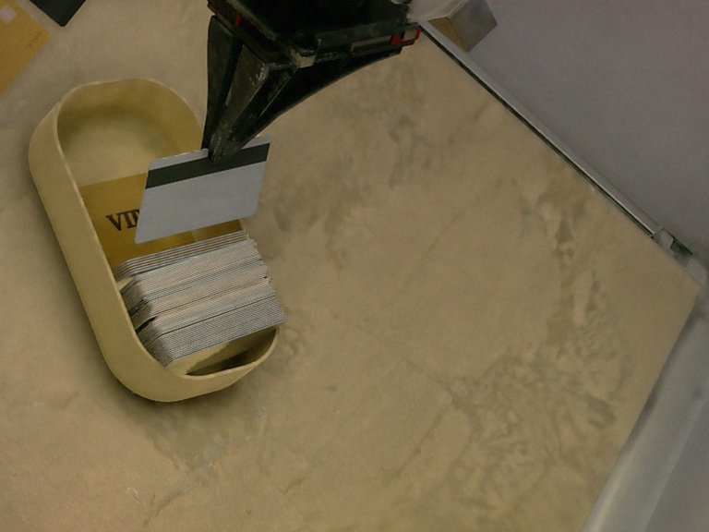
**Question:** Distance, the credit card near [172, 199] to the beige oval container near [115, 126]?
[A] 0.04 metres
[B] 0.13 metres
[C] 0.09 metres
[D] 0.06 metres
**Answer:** B

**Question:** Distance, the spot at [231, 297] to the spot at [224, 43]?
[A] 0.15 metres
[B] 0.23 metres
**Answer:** A

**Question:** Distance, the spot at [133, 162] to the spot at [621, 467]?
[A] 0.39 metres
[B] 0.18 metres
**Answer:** A

